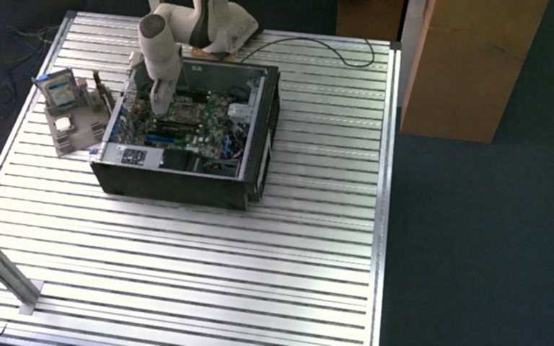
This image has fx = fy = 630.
Input: Need depth of the graphics card located at (99, 87) from the camera. Don't use digits.
Output: two hundred four centimetres
Input: Find the distance between the grey parts holder located at (83, 129) and the camera. Don't use digits.
Output: two hundred centimetres
Input: Along the viewing direction, how far away is the hard drive located at (64, 80)? Don't use digits.
Output: one hundred ninety-five centimetres
Input: I need to know: is the spot at (442, 264) nearer the camera than the spot at (41, 122) is? Write 1 for yes and 0 for no.
Output: 0
